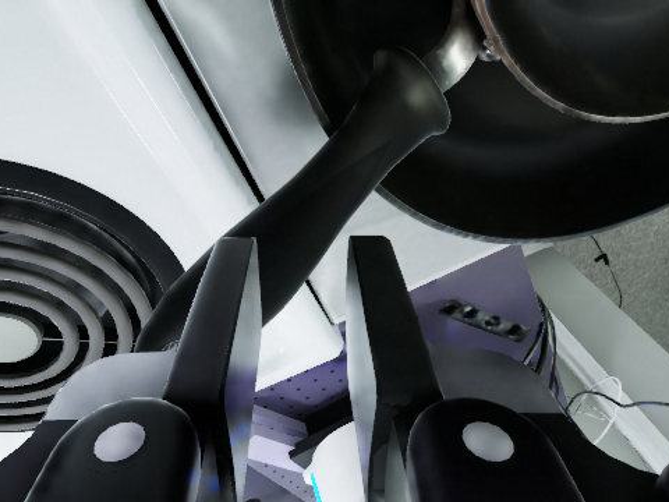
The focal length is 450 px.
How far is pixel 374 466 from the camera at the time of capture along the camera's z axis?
50mm

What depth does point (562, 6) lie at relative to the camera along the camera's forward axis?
189mm

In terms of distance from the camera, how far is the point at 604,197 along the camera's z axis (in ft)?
0.751

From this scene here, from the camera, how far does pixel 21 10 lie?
14.9 centimetres

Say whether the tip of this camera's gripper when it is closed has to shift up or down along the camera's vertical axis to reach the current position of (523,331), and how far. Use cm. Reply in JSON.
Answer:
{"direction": "down", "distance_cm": 10.7}

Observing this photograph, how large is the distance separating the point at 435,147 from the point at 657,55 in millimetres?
100

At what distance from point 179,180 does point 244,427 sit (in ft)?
0.529

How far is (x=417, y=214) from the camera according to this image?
18.2cm

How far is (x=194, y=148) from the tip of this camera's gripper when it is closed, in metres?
0.123

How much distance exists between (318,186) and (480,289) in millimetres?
483

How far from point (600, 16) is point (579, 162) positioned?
0.069 metres

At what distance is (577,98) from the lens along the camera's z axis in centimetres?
18.7

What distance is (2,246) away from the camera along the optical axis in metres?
0.185

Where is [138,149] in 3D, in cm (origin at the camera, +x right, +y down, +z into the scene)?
(-8.5, -4.4, 18.8)

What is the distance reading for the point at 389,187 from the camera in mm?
176

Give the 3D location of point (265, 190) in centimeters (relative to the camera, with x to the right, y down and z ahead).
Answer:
(-3.3, -2.9, 21.3)

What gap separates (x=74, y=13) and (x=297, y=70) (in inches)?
3.30

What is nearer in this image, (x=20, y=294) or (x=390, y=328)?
(x=390, y=328)

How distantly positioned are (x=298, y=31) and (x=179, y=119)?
6.1 cm

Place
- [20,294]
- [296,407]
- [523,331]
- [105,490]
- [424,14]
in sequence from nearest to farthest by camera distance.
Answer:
[105,490], [424,14], [20,294], [296,407], [523,331]

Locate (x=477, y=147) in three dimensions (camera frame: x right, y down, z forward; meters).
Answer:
(0.069, -0.051, 0.224)

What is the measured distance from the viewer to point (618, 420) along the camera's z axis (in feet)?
4.091

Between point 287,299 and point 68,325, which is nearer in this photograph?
point 287,299

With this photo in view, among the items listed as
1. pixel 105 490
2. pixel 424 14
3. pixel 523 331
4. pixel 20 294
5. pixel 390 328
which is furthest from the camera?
pixel 523 331

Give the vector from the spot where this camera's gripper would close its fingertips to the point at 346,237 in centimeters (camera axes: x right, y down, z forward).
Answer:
(1.1, -1.4, 16.3)

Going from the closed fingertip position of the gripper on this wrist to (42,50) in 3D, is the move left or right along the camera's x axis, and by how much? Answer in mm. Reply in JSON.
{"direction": "left", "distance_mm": 101}

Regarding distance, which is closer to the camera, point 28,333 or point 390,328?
point 390,328
